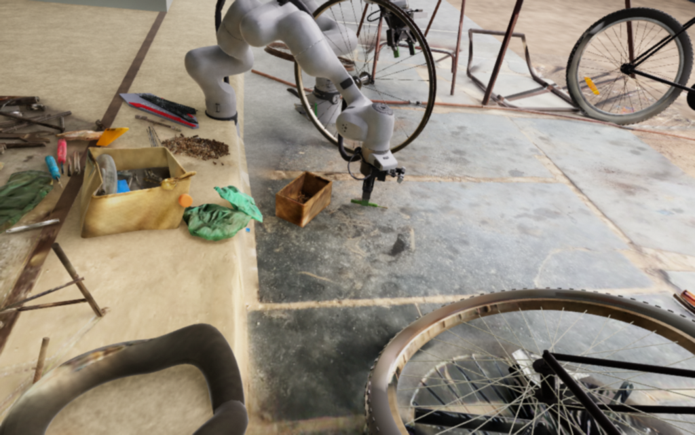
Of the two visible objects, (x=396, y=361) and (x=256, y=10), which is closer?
(x=396, y=361)

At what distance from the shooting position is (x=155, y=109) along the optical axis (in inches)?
70.87

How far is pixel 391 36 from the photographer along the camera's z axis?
1850 millimetres

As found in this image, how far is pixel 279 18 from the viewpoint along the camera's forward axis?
1.471 metres

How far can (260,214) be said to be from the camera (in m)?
1.395

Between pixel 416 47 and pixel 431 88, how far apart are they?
1.100m

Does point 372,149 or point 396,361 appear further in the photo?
point 372,149

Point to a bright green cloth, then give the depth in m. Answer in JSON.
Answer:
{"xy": [223, 227], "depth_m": 1.275}

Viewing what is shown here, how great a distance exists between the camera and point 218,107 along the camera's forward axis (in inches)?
71.22

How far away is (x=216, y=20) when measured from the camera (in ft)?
5.881

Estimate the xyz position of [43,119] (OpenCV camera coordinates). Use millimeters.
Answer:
(-988, -319, 1619)

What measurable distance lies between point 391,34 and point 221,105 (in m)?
0.680

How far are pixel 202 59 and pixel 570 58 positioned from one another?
78.78 inches

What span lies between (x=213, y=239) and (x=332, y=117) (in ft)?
3.727

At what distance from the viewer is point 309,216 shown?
63.16 inches

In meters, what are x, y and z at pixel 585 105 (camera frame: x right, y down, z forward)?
(1.313, -0.616, 2.747)

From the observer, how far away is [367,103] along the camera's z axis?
1.608 metres

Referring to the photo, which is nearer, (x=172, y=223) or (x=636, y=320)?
(x=636, y=320)

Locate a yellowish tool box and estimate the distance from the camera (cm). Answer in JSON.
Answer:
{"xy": [136, 215], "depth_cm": 123.3}

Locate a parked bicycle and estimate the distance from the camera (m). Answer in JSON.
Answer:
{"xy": [674, 25], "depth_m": 2.504}

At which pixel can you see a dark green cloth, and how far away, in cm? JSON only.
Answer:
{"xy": [13, 197], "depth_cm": 125.4}
